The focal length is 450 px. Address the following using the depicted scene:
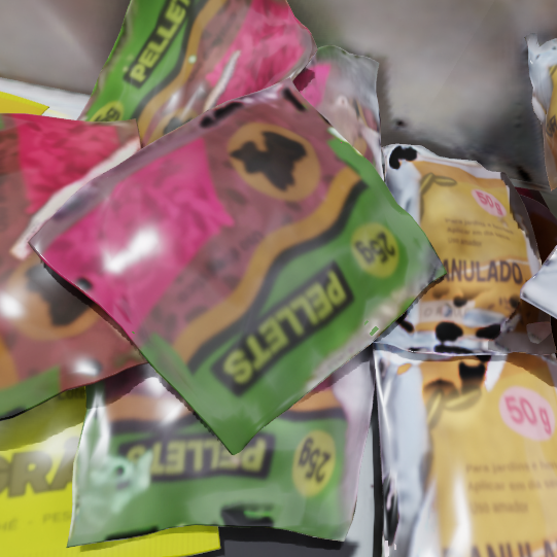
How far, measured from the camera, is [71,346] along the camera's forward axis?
0.099 m

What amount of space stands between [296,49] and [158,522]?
0.141 meters

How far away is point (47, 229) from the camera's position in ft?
0.326

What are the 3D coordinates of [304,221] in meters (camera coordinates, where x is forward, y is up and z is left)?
(0.124, 0.015, -0.007)

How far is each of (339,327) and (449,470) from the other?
0.044 meters

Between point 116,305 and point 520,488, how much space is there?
105 millimetres

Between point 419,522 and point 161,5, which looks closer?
point 419,522

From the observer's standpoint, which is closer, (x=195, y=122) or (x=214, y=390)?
(x=214, y=390)

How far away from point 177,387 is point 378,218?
76 millimetres

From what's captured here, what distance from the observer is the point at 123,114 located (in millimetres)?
136

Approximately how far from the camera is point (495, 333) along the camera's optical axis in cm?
13.4

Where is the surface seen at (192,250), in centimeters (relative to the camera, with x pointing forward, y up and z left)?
(10.7, 0.7, 2.1)

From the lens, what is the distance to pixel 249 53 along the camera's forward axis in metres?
0.139

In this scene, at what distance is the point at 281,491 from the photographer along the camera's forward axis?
10.7 cm

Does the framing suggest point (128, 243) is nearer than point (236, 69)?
Yes

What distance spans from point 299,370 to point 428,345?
4.2cm

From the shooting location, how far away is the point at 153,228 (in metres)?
0.106

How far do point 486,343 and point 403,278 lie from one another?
0.097 feet

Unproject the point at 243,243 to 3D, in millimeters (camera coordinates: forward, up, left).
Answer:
(114, 9, 9)

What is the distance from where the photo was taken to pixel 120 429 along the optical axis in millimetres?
104

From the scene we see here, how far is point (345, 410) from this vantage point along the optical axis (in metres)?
0.126
